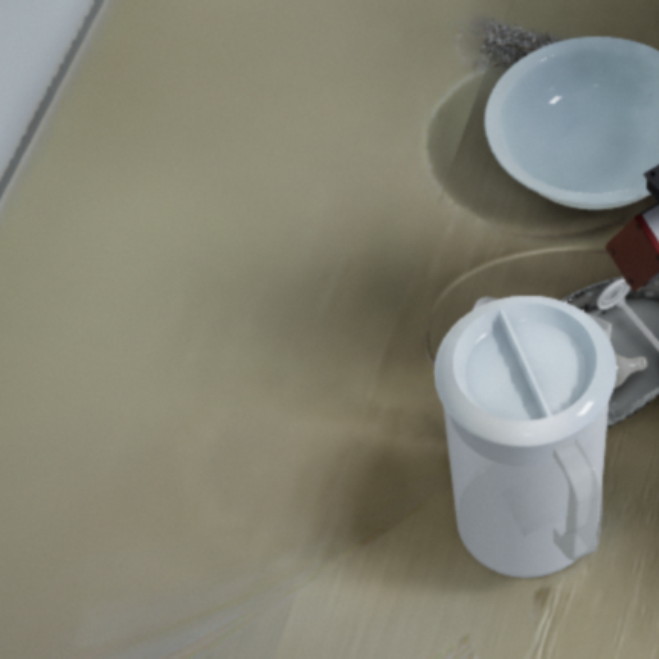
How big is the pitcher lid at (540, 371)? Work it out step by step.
Physical span ≈ 13.4 cm
Endpoints: (434, 371), (616, 371)
Apparent span = 616 - 434 = 182 px
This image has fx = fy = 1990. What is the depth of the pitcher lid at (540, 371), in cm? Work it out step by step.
Depth = focal length · physical span / apparent span = 1990 · 13.4 / 182 = 146.5 cm
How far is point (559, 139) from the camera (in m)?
1.878
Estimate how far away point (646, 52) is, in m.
1.868
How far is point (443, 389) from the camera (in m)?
1.468
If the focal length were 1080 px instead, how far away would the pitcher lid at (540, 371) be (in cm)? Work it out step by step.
Depth = focal length · physical span / apparent span = 1080 · 13.4 / 182 = 79.5 cm
